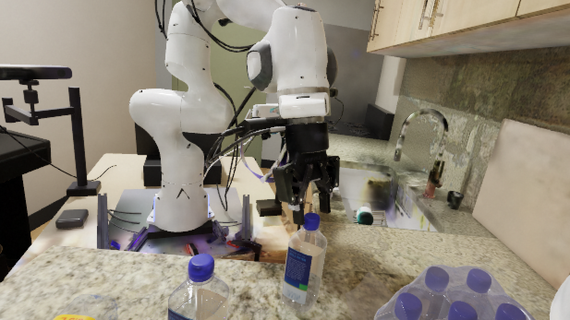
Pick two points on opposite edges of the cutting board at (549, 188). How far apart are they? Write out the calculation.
True size ≈ 36.3 cm
Edge pixels: (525, 263), (567, 134)
Size in the image = √((567 − 525)² + (263 − 134)²) = 136 px
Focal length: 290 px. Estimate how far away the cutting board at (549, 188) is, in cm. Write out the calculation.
Distance from the camera = focal length × true size / size in the image = 290 × 36.3 / 136 = 77.4 cm
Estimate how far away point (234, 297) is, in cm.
54.2
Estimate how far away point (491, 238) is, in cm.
91.8
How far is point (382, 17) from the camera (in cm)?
164.3
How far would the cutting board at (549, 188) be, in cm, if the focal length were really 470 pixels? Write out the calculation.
Distance from the camera = focal length × true size / size in the image = 470 × 36.3 / 136 = 125.4 cm
